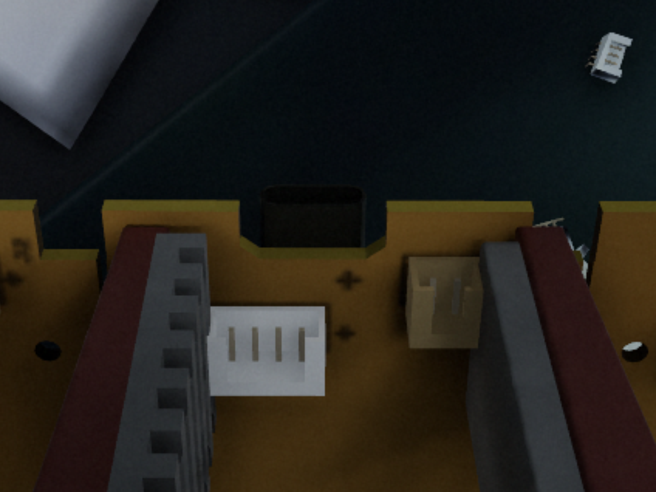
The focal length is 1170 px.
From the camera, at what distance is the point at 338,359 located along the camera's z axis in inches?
4.10

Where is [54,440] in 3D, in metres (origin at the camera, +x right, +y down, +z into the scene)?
(-0.018, 0.012, 0.076)

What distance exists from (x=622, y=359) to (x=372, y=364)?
0.022 metres

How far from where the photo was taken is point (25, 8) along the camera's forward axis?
27.0 cm

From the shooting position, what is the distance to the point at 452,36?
0.901ft

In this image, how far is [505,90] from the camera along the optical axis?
0.273 metres

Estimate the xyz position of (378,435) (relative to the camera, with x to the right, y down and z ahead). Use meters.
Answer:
(0.005, 0.017, 0.110)

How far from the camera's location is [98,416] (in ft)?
0.254

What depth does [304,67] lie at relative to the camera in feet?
0.889

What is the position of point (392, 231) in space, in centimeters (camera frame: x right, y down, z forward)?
(0.5, -0.1, 9.6)

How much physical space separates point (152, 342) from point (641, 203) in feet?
0.137

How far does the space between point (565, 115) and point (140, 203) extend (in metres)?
0.193

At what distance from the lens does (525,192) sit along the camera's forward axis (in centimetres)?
26.9

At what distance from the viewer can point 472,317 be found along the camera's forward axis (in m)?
0.096

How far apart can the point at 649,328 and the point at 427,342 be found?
0.80 inches

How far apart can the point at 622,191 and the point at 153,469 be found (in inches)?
8.43

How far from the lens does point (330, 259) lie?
0.321 ft
